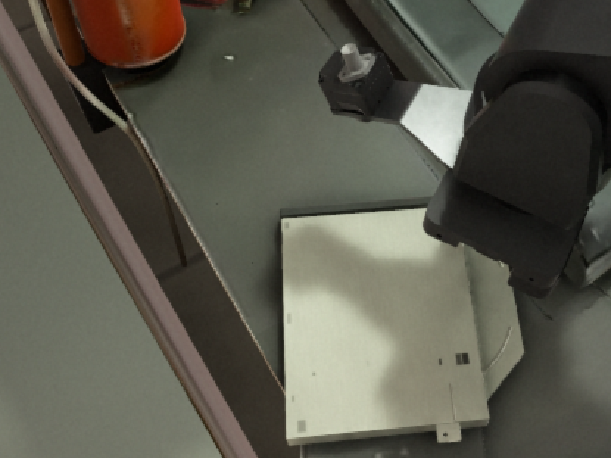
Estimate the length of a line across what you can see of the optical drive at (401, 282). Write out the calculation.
Actual span ≈ 13.4 cm
Endpoints: (399, 199), (405, 434)
Span in the image = sqrt((405 - 399)^2 + (434 - 199)^2) = 235 px
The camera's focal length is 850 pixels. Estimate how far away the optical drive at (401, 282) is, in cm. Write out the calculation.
Depth = focal length * actual span / span in the image = 850 * 13.4 / 235 = 48.5 cm
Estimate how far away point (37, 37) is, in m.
1.553
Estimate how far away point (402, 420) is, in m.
0.429
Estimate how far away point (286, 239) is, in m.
0.483
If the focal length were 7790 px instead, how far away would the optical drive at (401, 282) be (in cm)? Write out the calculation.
Depth = focal length * actual span / span in the image = 7790 * 13.4 / 235 = 444.2 cm
